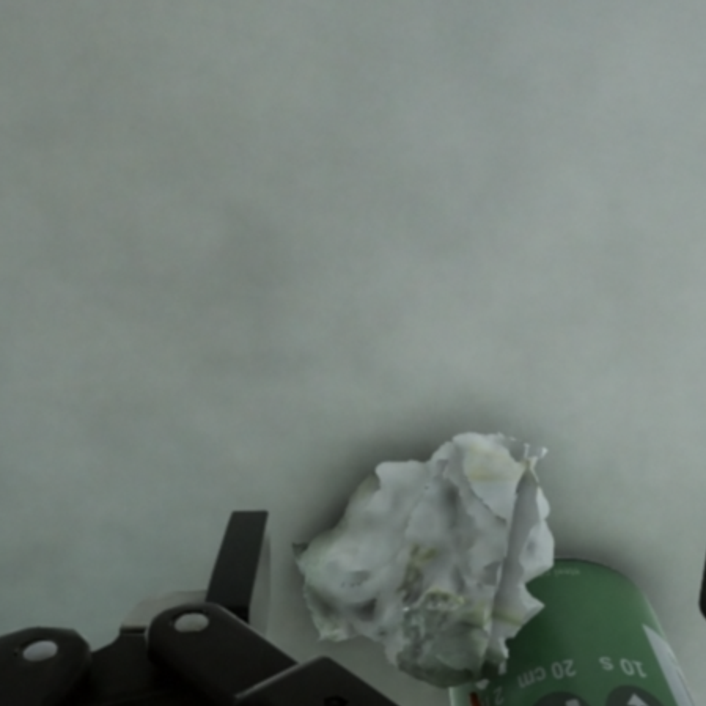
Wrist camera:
depth from camera for the crumpled tissue at <458, 573> Answer: 190 mm.
Camera distance of pixel <74, 401>? Answer: 211 mm.
Find the distance between pixel <543, 109> and the camera. Answer: 180 mm.
At what distance from the camera does pixel <57, 225> appear? Answer: 191 mm.
